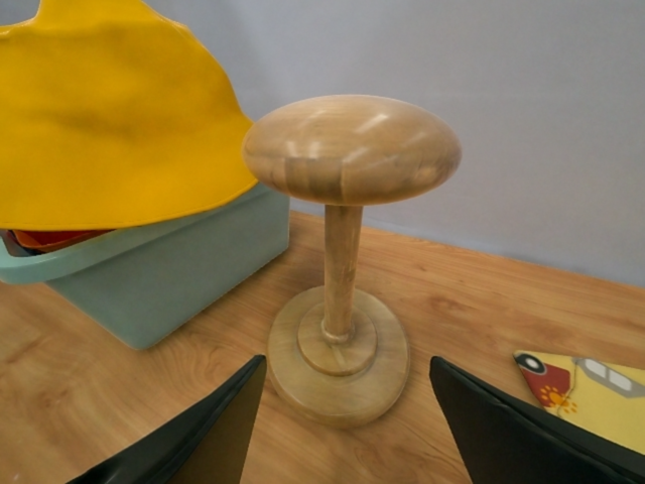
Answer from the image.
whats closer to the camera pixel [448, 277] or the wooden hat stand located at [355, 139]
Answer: the wooden hat stand located at [355, 139]
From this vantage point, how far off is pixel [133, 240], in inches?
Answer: about 7.0 inches
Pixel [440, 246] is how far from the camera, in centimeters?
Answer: about 40.6 centimeters
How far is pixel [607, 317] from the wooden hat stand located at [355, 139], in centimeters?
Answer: about 41.7 centimeters
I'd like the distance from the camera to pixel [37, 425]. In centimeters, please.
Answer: about 19.2 centimeters
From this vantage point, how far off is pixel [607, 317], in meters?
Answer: about 0.281 meters
